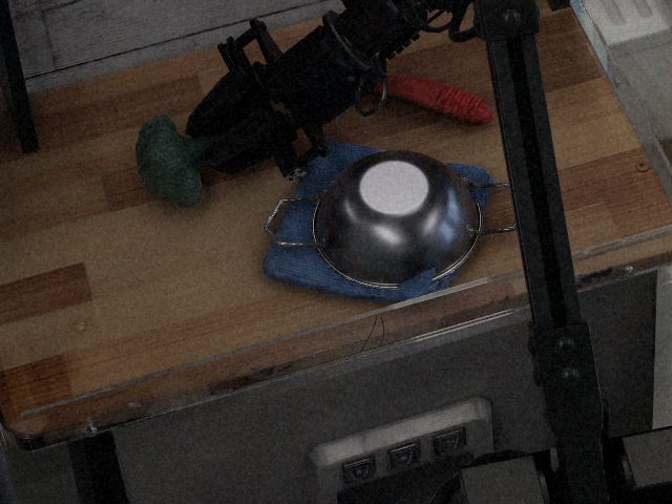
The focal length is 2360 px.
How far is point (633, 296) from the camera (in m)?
1.383
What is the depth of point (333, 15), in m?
1.335
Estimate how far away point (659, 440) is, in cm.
105.7
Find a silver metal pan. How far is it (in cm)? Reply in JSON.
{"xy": [368, 224], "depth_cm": 130.2}
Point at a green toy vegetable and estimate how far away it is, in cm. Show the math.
Position in the image: (174, 158)
Endpoints: (135, 148), (201, 170)
Span in the image = sqrt((201 - 135)^2 + (170 - 148)^2) = 70 px
Real span: about 4.0 cm
Distance from the camera = focal length * real span / span in the image = 2360 * 4.0 / 70 = 134.9 cm
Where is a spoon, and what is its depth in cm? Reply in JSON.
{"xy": [474, 109], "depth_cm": 138.4}
